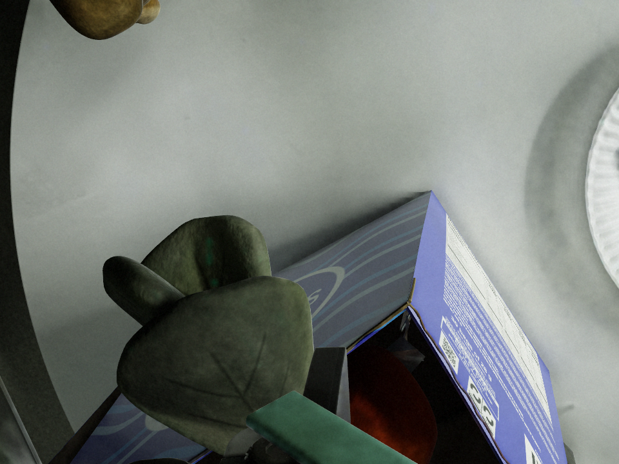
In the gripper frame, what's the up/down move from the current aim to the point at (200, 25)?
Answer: Roughly 8.5 cm up.
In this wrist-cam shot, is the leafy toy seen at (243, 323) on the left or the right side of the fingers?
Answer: I'm going with left.
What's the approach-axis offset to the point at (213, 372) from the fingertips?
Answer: 3.4 cm along the approach axis.
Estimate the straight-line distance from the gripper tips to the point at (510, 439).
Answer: The fingertips are 12.4 cm from the point at (510, 439).
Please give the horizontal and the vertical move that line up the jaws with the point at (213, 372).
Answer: Needs 8.5 cm to the left and 2.1 cm down to point at the point at (213, 372).
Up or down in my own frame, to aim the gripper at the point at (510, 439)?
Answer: For pointing at the point at (510, 439), the required vertical shift in the tool frame is down.
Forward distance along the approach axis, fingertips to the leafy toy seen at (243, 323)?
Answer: 3.3 cm in the pointing direction.
